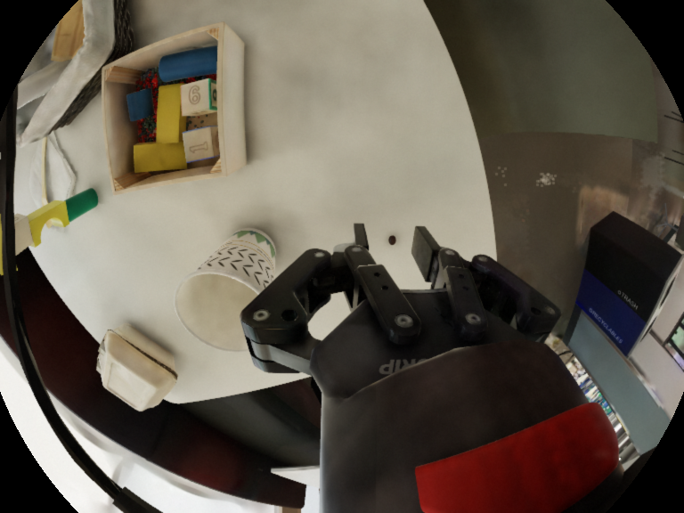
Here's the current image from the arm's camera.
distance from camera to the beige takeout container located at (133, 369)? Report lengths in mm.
about 278 mm

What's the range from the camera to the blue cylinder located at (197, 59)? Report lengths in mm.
about 146 mm

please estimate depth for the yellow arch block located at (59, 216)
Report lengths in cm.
about 15.2 cm

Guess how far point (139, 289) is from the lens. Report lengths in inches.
about 11.5 in

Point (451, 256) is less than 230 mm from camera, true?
yep

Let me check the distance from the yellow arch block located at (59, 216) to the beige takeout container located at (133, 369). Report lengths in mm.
about 257 mm

